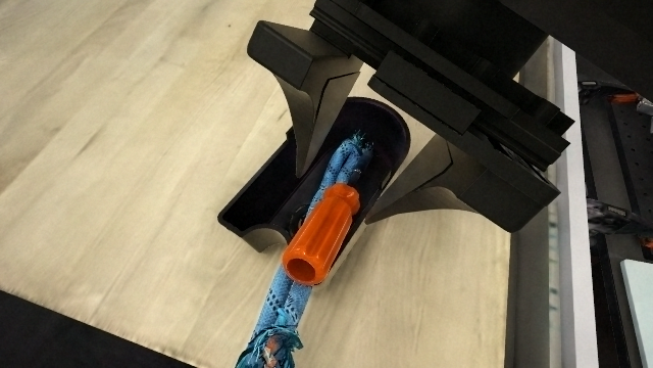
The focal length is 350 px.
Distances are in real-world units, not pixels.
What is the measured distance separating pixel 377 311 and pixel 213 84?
325 mm

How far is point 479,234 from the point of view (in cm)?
31.2

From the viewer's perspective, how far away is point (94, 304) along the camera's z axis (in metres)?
0.292

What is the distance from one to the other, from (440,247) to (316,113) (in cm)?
21.1

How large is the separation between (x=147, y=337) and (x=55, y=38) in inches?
18.20

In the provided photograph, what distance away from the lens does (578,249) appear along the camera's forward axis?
355 mm

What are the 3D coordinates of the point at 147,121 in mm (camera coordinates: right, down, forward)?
(-206, -72, 402)

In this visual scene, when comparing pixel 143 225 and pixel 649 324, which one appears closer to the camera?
pixel 143 225

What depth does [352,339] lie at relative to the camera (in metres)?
0.270

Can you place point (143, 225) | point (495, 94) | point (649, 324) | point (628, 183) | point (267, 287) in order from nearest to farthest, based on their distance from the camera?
point (495, 94) < point (267, 287) < point (143, 225) < point (649, 324) < point (628, 183)

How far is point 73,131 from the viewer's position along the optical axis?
39.7 cm

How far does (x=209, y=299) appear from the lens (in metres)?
0.291

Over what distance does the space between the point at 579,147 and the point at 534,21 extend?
0.452 metres

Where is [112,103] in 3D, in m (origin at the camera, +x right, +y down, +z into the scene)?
(-0.257, -0.096, 0.419)

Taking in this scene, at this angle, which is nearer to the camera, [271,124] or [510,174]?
[510,174]

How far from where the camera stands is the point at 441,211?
0.326 meters

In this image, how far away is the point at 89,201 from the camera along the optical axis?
0.346m
